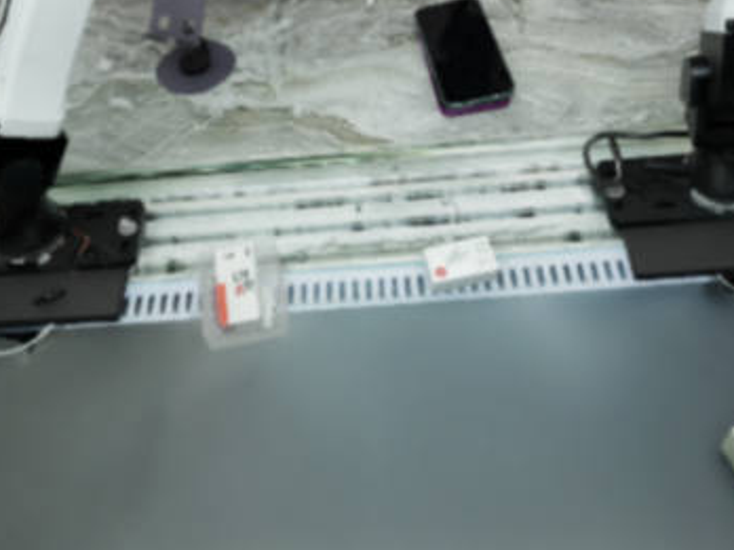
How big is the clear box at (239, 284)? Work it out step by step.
Actual size ≈ 8.7 cm
Edge pixels: (233, 244), (248, 343)
Size in the image = sqrt((248 - 233)^2 + (343 - 244)^2) = 100 px
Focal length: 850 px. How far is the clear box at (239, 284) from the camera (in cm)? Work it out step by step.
Depth = focal length * actual size / size in the image = 850 * 8.7 / 100 = 73.9 cm
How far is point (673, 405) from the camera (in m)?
0.623
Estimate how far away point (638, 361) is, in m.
0.648
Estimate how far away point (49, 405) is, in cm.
67.8
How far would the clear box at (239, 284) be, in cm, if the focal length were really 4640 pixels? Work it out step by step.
Depth = focal length * actual size / size in the image = 4640 * 8.7 / 100 = 403.7 cm
